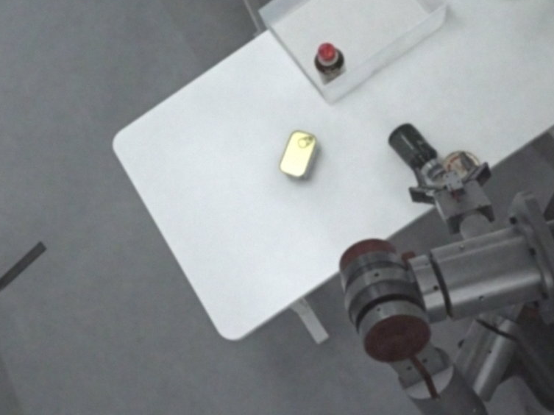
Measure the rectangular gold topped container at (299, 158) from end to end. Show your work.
True size ≈ 10.5 cm
Edges: (290, 177), (307, 132)
Size in the image = √((307 − 290)² + (177 − 132)²) = 48 px
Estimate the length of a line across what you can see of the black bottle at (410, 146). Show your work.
True size ≈ 11.7 cm
Edges: (394, 128), (431, 169)
Size in the image = √((431 − 394)² + (169 − 128)²) = 55 px
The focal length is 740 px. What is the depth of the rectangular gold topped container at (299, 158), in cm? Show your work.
Depth = focal length × true size ÷ size in the image = 740 × 10.5 ÷ 48 = 161.9 cm
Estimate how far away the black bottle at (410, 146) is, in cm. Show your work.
Depth = focal length × true size ÷ size in the image = 740 × 11.7 ÷ 55 = 157.4 cm
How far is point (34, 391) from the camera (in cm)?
242.9
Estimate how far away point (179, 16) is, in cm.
279.7
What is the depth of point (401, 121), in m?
1.602
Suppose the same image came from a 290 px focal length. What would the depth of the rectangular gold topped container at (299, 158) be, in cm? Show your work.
Depth = focal length × true size ÷ size in the image = 290 × 10.5 ÷ 48 = 63.4 cm
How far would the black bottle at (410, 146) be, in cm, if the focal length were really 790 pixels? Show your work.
Depth = focal length × true size ÷ size in the image = 790 × 11.7 ÷ 55 = 168.1 cm
